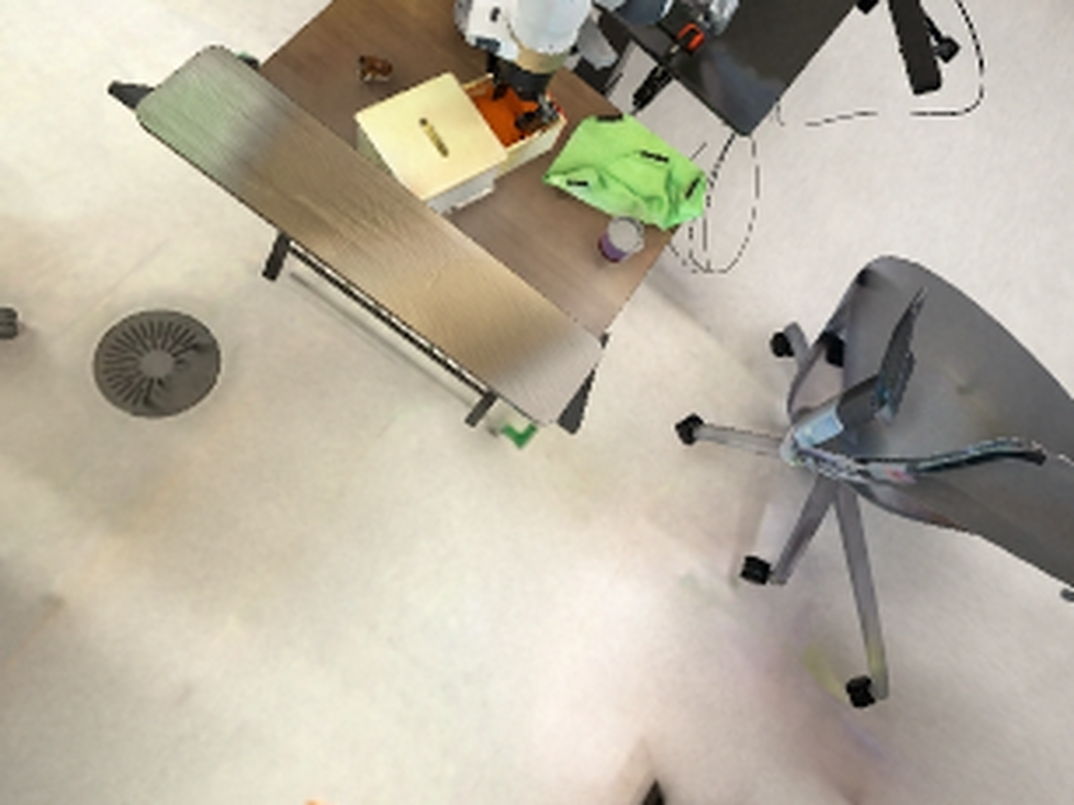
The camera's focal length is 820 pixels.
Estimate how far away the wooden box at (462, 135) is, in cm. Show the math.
Physical span ≈ 18.1 cm
Endpoints: (433, 77), (491, 192)
Span in the image = √((491 − 433)² + (192 − 77)²) = 129 px
Distance = focal length × physical span ÷ span in the image = 820 × 18.1 ÷ 129 = 115.1 cm
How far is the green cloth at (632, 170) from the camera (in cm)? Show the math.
Physical span ≈ 23.8 cm
Endpoints: (569, 140), (702, 203)
Span in the image = √((702 − 569)² + (203 − 140)²) = 147 px
Distance = focal length × physical span ÷ span in the image = 820 × 23.8 ÷ 147 = 132.8 cm
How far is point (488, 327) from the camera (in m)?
1.060
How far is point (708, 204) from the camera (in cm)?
221.3
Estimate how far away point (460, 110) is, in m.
1.140
